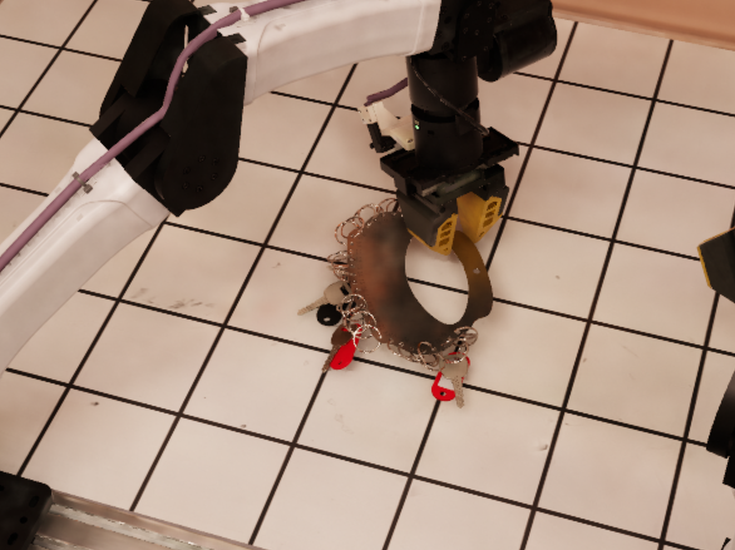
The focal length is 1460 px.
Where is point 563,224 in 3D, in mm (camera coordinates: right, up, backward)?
(179, 46, -1343)

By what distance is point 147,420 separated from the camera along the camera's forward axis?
1.198 meters

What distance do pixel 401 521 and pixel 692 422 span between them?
0.256 meters

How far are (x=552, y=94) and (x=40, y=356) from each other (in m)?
0.569

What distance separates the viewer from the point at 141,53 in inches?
40.39

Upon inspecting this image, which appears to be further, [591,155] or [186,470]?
[591,155]

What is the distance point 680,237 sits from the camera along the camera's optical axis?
133.1 cm

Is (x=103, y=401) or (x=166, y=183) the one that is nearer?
(x=166, y=183)

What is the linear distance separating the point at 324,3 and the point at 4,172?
479 millimetres

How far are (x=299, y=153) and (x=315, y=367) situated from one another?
26.4 cm

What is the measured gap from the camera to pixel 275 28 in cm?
102.1

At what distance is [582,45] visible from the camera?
1.513m

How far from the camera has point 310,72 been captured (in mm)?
1062

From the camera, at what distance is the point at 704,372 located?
48.28 inches

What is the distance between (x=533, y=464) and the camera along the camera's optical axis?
1.166 m

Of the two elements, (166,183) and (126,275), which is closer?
(166,183)

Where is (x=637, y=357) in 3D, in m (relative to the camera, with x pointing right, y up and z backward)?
(0.228, -0.070, -1.238)
